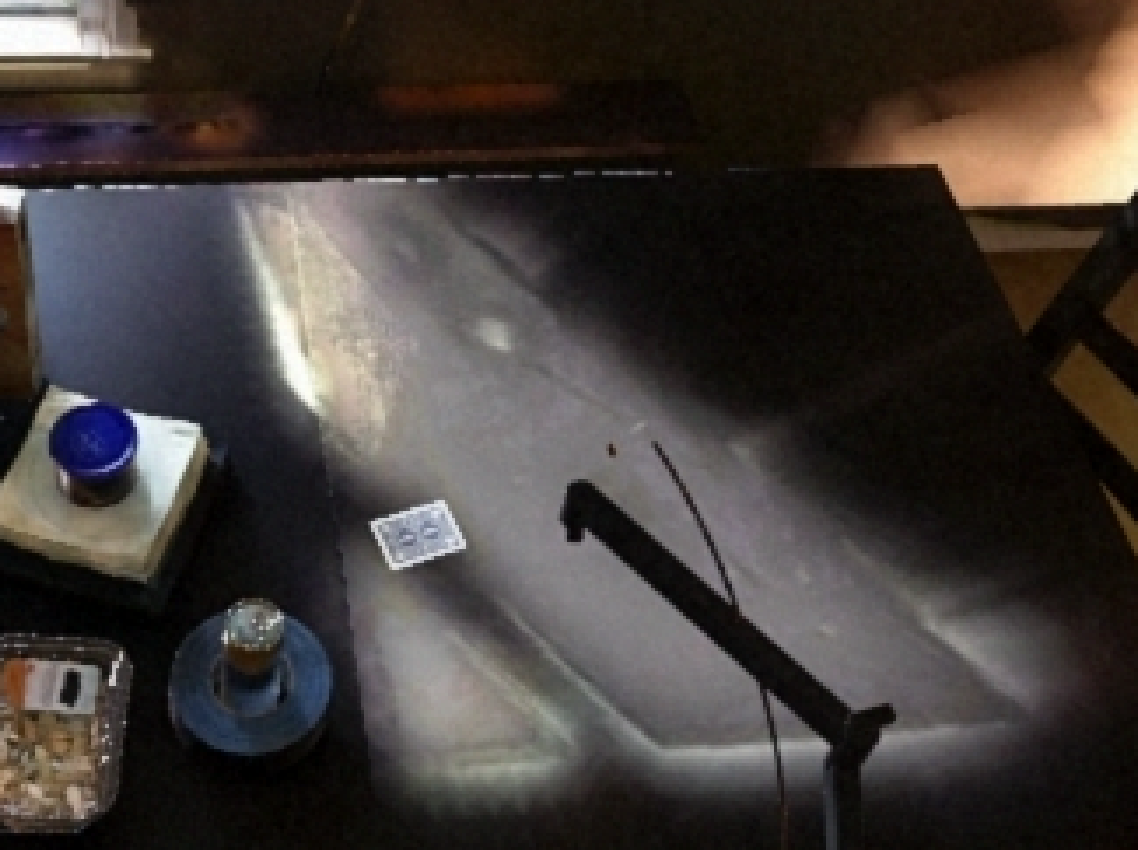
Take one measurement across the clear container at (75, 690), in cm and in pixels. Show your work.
Actual size ≈ 16.4 cm
Opposite edges: (31, 814), (53, 644)
Size in the image = sqrt((53 - 31)^2 + (814 - 644)^2) = 171 px
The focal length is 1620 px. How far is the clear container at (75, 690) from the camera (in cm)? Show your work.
Distance from the camera = focal length * actual size / size in the image = 1620 * 16.4 / 171 = 155.4 cm
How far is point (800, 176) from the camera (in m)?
2.202
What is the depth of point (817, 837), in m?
1.566
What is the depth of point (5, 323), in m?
1.704
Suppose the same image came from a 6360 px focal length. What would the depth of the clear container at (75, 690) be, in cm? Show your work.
Distance from the camera = focal length * actual size / size in the image = 6360 * 16.4 / 171 = 610.0 cm
